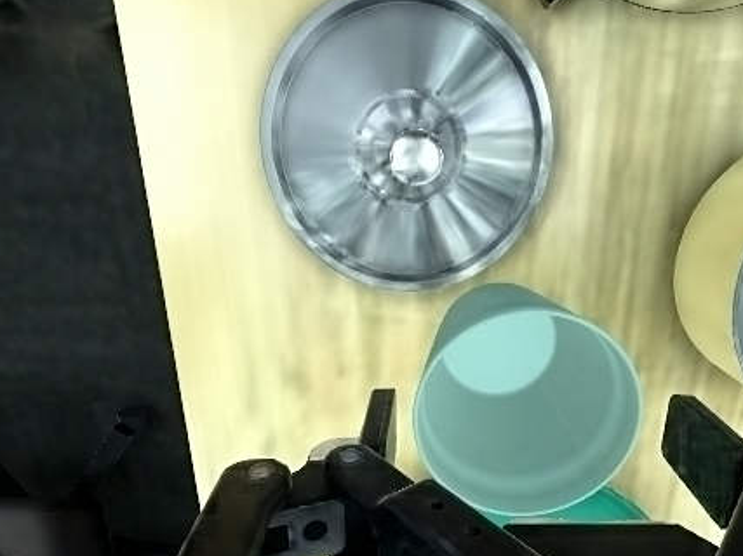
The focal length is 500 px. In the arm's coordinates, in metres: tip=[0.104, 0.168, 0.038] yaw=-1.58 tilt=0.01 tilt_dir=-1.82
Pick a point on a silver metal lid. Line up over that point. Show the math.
Silver metal lid: pixel (432, 120)
Where the gripper would land: (499, 336)
Offset right in the picture: about -0.034 m
Offset up in the picture: about 0.093 m
Picture right, in the arm's axes = (cos(yaw), sin(yaw)) = (cos(-1.58), sin(-1.58)) = (-0.009, -1.000)
Picture up, in the arm's axes = (-sin(yaw), cos(yaw)) = (1.000, -0.009)
Move = offset right * picture right + offset up * picture up = -0.034 * (-0.009, -1.000) + 0.093 * (1.000, -0.009) = (0.093, 0.033) m
Target = tip + move = (0.104, 0.168) + (0.093, 0.033) = (0.197, 0.201) m
Length of the move = sqrt(0.093^2 + 0.033^2) = 0.099 m
Lined up to begin with (within 0.02 m)? 0.099 >= 0.02, so no
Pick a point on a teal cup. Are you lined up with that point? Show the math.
Teal cup: pixel (491, 433)
Where the gripper would land: (499, 336)
Offset right in the picture: about -0.006 m
Offset up in the picture: about -0.033 m
Picture right, in the arm's axes = (cos(yaw), sin(yaw)) = (cos(-1.58), sin(-1.58)) = (-0.009, -1.000)
Picture up, in the arm's axes = (-sin(yaw), cos(yaw)) = (1.000, -0.009)
Move = offset right * picture right + offset up * picture up = -0.006 * (-0.009, -1.000) + (-0.033) * (1.000, -0.009) = (-0.033, 0.006) m
Target = tip + move = (0.104, 0.168) + (-0.033, 0.006) = (0.071, 0.174) m
Length of the move = sqrt((-0.033)^2 + 0.006^2) = 0.034 m
Lined up (within 0.02 m)? 0.034 >= 0.02, so no
